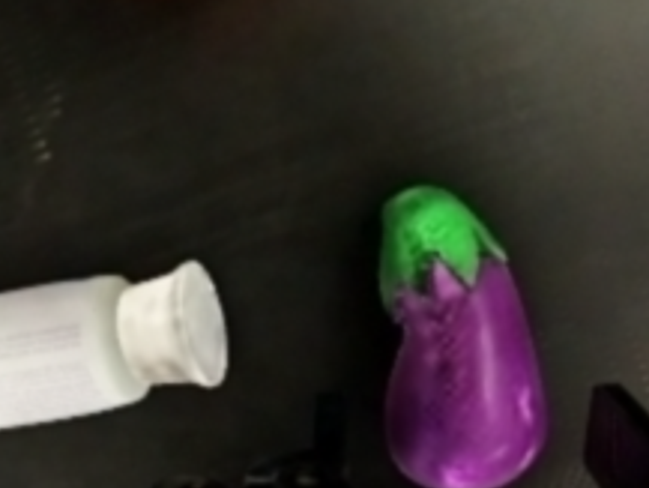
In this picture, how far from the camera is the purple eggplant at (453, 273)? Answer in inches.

6.1 inches.

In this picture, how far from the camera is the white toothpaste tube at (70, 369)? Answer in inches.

6.3 inches.

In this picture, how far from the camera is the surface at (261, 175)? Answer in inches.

7.2 inches.

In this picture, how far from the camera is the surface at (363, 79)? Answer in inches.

7.0 inches.

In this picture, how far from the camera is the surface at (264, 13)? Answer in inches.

6.9 inches.

